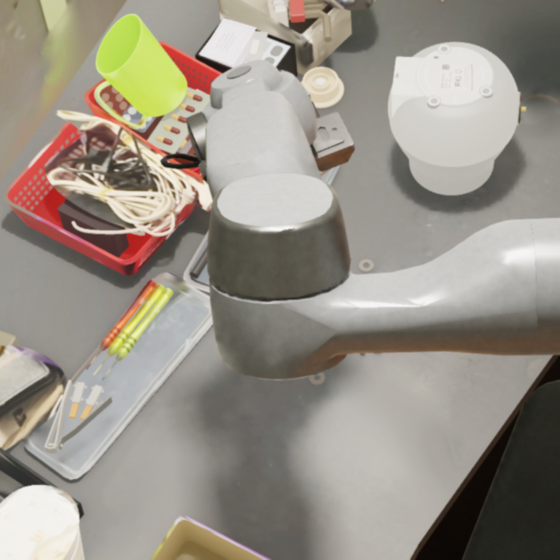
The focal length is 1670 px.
Query: Not the length, the width: how wide is the rounded white container located at (461,113)? Tell me briefly.
Result: Around 0.4 ft, I'd say.
Query: Estimate how far from the lens the green mug is. Tell me briefly.
Result: Looks like 6.0 ft.
